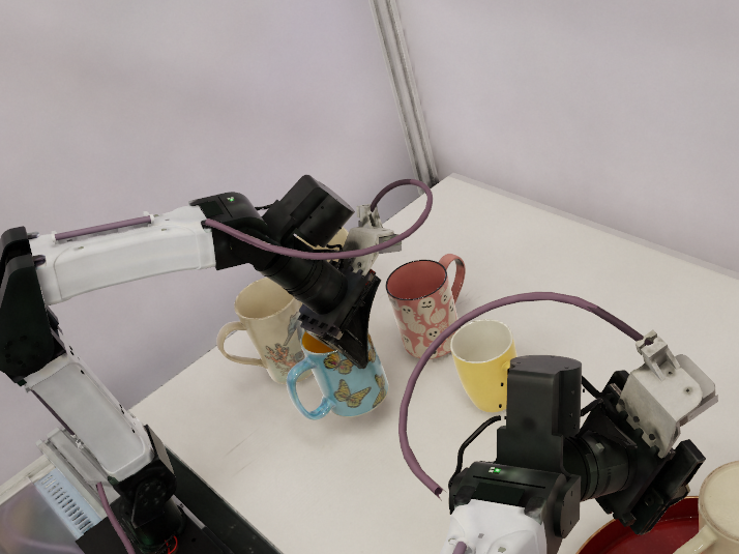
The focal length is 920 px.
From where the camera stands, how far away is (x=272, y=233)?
1017 millimetres

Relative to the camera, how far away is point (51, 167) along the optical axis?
1275 mm

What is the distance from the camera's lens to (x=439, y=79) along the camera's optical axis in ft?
5.16

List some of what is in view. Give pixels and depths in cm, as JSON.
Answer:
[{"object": "blue mug", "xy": [364, 391], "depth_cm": 117.7}, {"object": "pink mug", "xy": [425, 288], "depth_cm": 133.9}]

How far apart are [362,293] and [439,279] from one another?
9.38 inches

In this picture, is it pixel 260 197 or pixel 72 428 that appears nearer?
pixel 72 428

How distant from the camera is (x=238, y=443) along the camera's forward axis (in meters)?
1.29

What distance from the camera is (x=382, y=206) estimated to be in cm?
171.7

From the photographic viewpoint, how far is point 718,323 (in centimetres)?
123.9

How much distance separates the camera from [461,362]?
1159 millimetres

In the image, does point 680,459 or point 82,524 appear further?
point 82,524

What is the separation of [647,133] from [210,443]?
0.75 meters

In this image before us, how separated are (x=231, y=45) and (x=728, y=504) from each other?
94.1cm

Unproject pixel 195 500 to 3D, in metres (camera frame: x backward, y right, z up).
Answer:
(-1.255, -0.237, -0.304)

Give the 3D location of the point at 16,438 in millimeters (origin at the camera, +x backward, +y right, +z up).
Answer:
(-1379, -528, -241)

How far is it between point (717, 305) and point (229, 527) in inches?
28.40

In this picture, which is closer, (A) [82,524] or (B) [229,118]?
(A) [82,524]

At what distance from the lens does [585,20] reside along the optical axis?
125.4 cm
